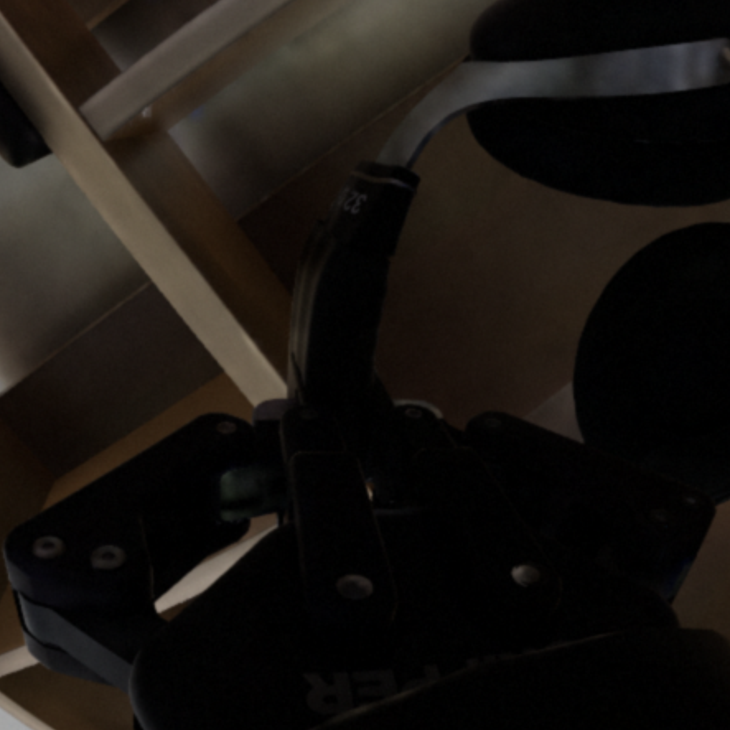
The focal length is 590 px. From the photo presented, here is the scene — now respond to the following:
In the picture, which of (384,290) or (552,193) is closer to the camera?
(384,290)

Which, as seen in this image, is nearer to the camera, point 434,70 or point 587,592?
point 587,592

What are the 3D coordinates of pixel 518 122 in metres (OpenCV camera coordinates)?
(0.042, -0.061, 0.144)

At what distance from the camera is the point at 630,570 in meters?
0.101

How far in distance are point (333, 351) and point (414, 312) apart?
357 mm

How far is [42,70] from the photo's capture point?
0.172m

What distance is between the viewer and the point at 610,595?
86mm

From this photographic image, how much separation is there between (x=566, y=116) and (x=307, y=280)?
0.256 ft

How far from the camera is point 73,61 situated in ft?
0.751

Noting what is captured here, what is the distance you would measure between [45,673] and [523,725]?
1.402ft

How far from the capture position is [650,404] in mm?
228

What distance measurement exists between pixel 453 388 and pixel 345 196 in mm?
393

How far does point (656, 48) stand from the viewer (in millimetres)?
108

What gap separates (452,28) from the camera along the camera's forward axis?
17.78 inches

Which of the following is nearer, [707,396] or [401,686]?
[401,686]

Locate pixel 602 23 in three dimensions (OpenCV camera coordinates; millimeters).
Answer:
(61, -76, 118)

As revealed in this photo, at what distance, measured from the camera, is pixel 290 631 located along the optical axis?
0.075m
